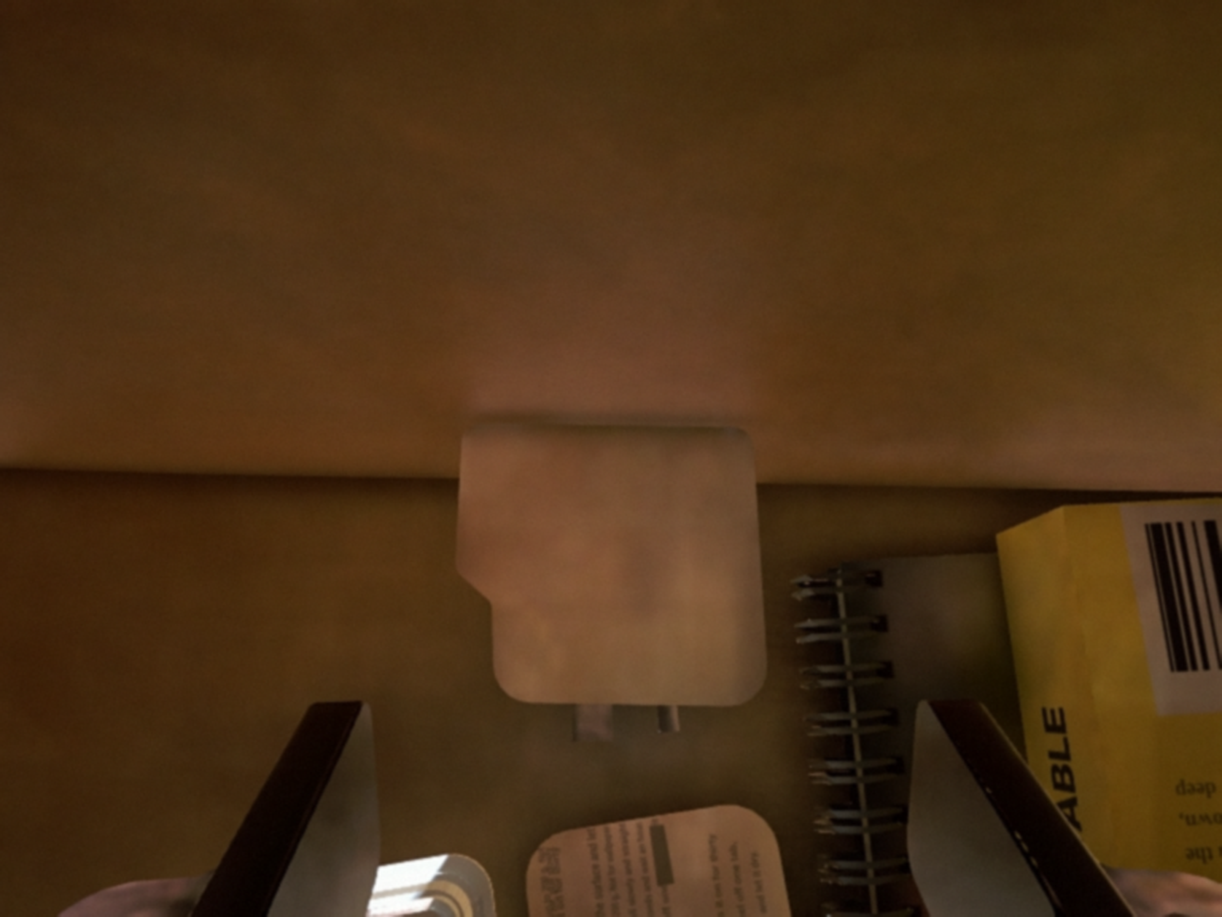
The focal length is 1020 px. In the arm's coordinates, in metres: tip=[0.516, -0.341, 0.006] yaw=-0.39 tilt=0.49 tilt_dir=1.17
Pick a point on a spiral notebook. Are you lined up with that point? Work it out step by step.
Spiral notebook: at (947, 632)
Spot straight below the gripper: (628, 731)
Error right in the picture ≈ 0.060 m
Error up in the picture ≈ 0.018 m
Picture right, in the arm's axes = (cos(yaw), sin(yaw)) = (cos(-0.39), sin(-0.39)) = (0.925, -0.380)
Picture up, in the arm's axes = (-sin(yaw), cos(yaw)) = (0.380, 0.925)
Move = error right × picture right + error up × picture up = 0.060 × (0.925, -0.380) + 0.018 × (0.380, 0.925) = (0.062, -0.006) m
Goal = tip + move = (0.516, -0.341) + (0.062, -0.006) = (0.578, -0.347) m
Distance to move = √(0.062² + (-0.006)²) = 0.062 m
Lined up (within 0.02 m)? 0.062 ≥ 0.02, so no
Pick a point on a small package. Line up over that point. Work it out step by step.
Small package: at (586, 559)
Spot straight below the gripper: (628, 731)
Error right in the picture ≈ -0.008 m
Error up in the picture ≈ 0.027 m
Picture right, in the arm's axes = (cos(yaw), sin(yaw)) = (cos(-0.39), sin(-0.39)) = (0.925, -0.380)
Picture up, in the arm's axes = (-sin(yaw), cos(yaw)) = (0.380, 0.925)
Move = error right × picture right + error up × picture up = -0.008 × (0.925, -0.380) + 0.027 × (0.380, 0.925) = (0.003, 0.028) m
Goal = tip + move = (0.516, -0.341) + (0.003, 0.028) = (0.519, -0.313) m
Distance to move = √(0.003² + 0.028²) = 0.028 m
Already lined up (within 0.02 m)? 0.028 ≥ 0.02, so no
